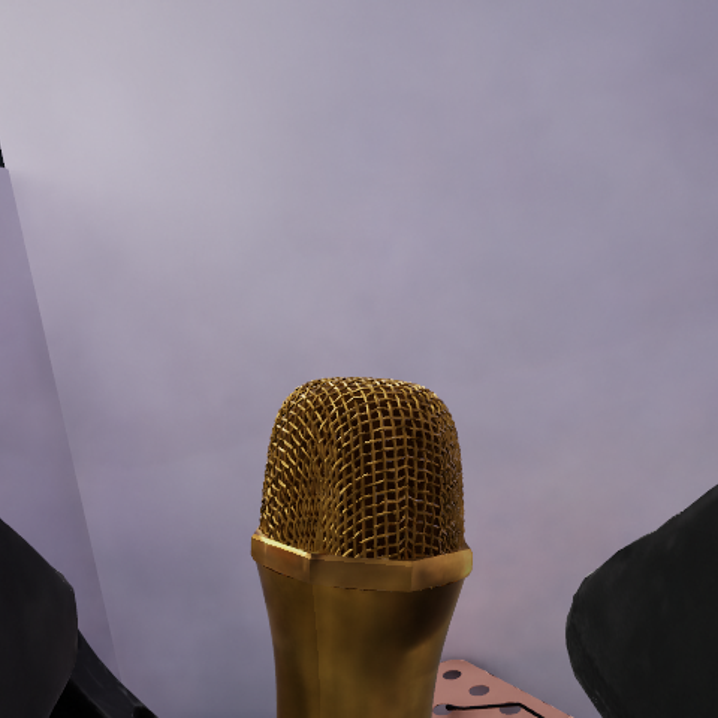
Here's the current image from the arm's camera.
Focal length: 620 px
- 0.01 m forward along the gripper axis — would that still leave it short of the gold microphone?
- yes
- Is my end effector aligned on the spot at x=299, y=628 inside 0.05 m?
- yes
- Determine the left-right offset of the spot at x=412, y=715 from the fingertips. Tell me briefly.
- Something like 0.02 m right.
- The spot at x=283, y=709: how do the jaws need to move on all three axes to get there? Tell me briefly.
- 0.01 m left, 0.05 m down and 0.04 m forward, gripper frame.
- Up or down in the image to point at the gold microphone? Answer in a sentence.
- The gripper should go down.
